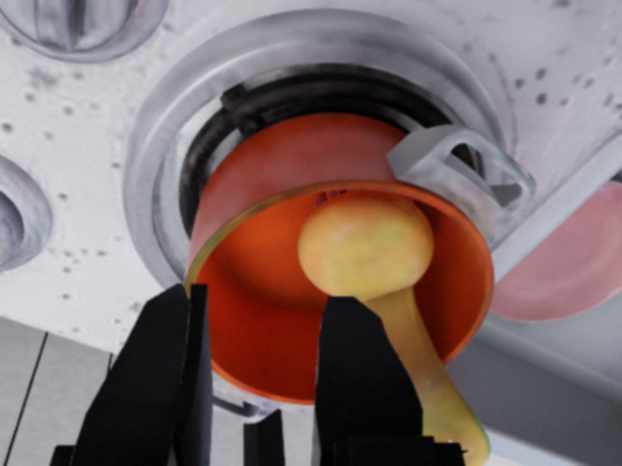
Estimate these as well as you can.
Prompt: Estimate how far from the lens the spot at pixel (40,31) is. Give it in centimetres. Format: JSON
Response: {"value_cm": 15.6}

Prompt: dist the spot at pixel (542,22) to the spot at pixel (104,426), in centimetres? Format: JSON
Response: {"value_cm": 16.8}

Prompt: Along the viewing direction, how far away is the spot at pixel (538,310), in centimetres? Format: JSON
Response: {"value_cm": 35.9}

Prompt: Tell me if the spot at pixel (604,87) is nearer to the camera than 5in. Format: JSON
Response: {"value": false}

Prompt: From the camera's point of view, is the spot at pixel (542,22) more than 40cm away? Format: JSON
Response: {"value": false}

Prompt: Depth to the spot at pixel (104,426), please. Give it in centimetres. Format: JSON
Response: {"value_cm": 9.4}

